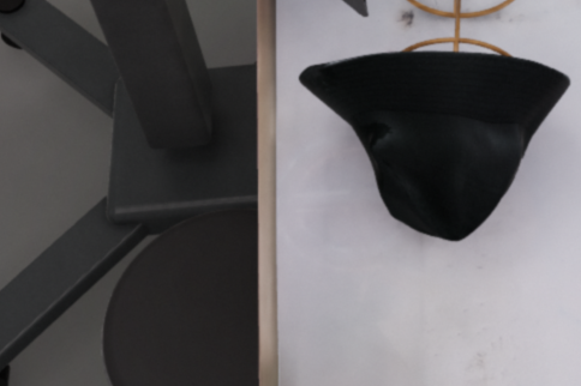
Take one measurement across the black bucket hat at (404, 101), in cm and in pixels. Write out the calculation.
Actual span ≈ 22.3 cm
Endpoints: (335, 61), (518, 169)
Span in pixels = √((518 − 335)² + (169 − 61)²) = 212 px
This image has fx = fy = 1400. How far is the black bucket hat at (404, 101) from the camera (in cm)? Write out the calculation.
Distance from the camera = focal length × actual span ÷ span in pixels = 1400 × 22.3 ÷ 212 = 147.3 cm
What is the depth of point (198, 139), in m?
2.149
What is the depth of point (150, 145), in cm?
216.2
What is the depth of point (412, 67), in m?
1.407
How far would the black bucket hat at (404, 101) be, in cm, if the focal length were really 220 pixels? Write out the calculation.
Distance from the camera = focal length × actual span ÷ span in pixels = 220 × 22.3 ÷ 212 = 23.1 cm
